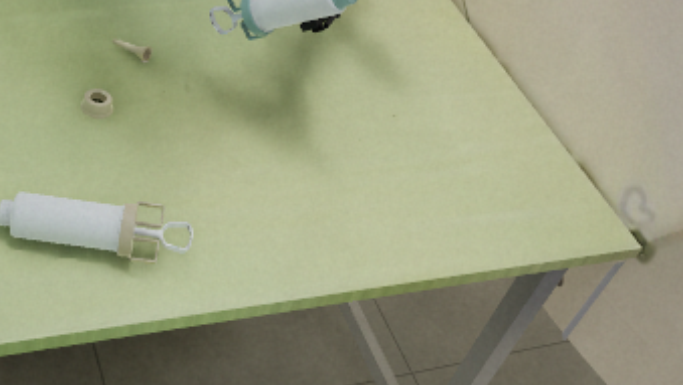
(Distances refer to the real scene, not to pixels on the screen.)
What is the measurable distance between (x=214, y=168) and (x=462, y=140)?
0.34 m

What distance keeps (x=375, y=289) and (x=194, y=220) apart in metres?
0.20

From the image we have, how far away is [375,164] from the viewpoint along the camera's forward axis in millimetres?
1072

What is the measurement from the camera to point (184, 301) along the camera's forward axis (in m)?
0.85

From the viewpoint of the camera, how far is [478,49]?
133.2 centimetres

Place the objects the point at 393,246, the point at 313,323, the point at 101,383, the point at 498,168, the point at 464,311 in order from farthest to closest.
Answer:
the point at 464,311, the point at 313,323, the point at 101,383, the point at 498,168, the point at 393,246

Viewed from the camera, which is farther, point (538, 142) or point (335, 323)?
point (335, 323)

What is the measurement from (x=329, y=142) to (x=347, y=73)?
0.15 meters

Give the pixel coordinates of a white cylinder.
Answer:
[299,7]

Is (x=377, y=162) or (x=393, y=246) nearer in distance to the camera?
(x=393, y=246)

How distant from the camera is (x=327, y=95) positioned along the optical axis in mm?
1143

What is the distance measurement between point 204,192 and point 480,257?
31.6 centimetres

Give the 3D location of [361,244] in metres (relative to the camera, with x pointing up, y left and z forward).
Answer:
(-0.057, -0.022, 0.967)

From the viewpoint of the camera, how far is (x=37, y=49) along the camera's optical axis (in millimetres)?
1046

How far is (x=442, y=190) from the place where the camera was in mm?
1073

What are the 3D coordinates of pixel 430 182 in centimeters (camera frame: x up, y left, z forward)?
(1.2, -10.7, 107.7)

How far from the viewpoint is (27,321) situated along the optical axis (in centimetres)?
78.2

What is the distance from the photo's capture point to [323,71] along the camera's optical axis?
1.18 m
